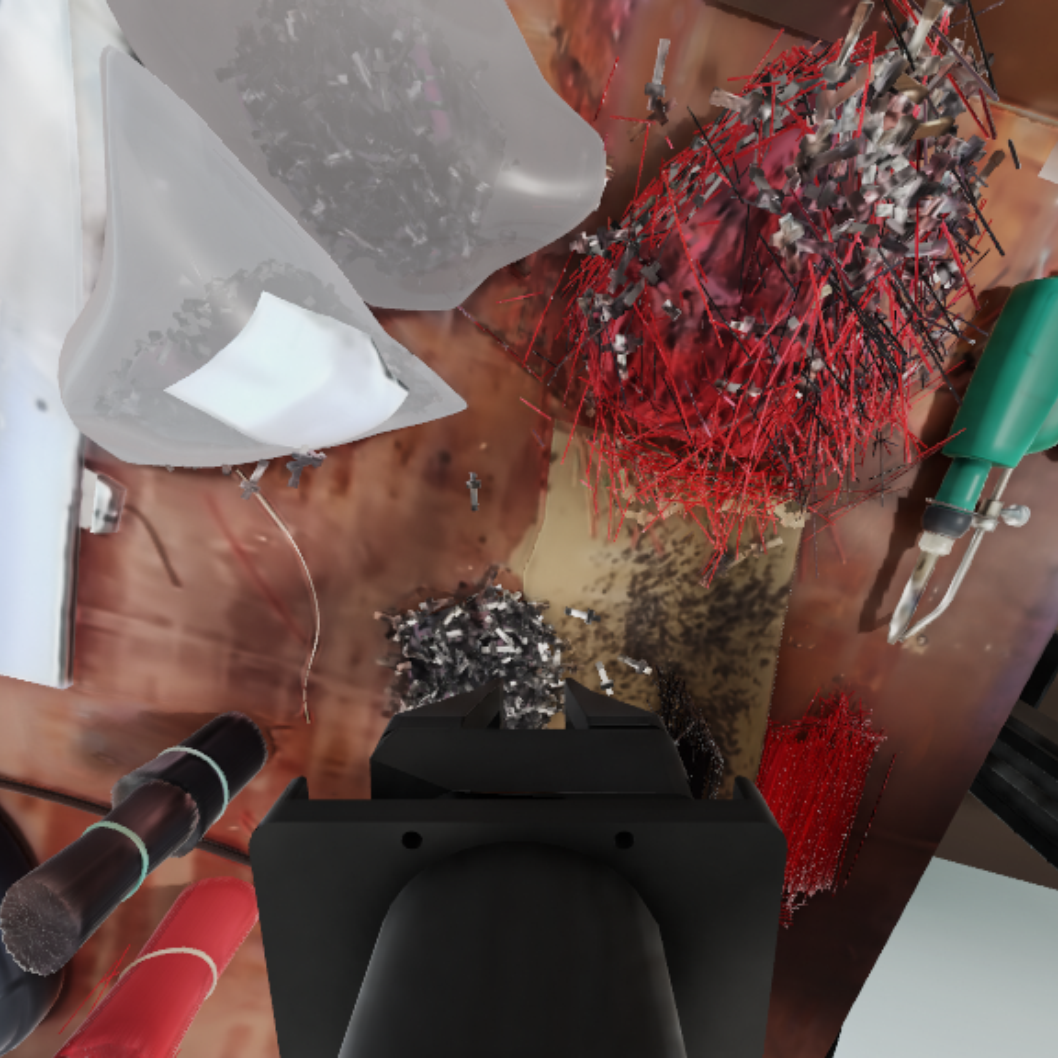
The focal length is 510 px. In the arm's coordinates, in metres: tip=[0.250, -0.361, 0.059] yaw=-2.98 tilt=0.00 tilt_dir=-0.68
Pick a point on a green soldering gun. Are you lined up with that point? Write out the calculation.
Green soldering gun: pixel (1018, 397)
Going straight down, the gripper lands at: (538, 622)
Error right in the image ≈ 0.219 m
Error up in the image ≈ 0.116 m
Image right, in the arm's axes = (cos(yaw), sin(yaw)) = (cos(-2.98), sin(-2.98)) = (-0.987, -0.161)
Image up, in the arm's axes = (-sin(yaw), cos(yaw)) = (0.161, -0.987)
Move = error right × image right + error up × image up = 0.219 × (-0.987, -0.161) + 0.116 × (0.161, -0.987) = (-0.197, -0.150) m
New position = tip + move = (0.250, -0.361) + (-0.197, -0.150) = (0.053, -0.511) m
Length of the move = √((-0.197)² + (-0.150)²) = 0.248 m
Lined up (within 0.02 m)? 0.248 ≥ 0.02, so no
